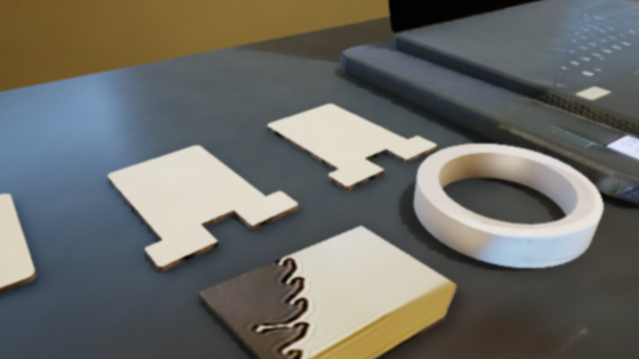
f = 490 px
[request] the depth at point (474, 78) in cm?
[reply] 41
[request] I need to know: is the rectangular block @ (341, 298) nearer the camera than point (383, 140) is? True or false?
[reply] True
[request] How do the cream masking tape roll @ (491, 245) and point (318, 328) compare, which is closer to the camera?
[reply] point (318, 328)
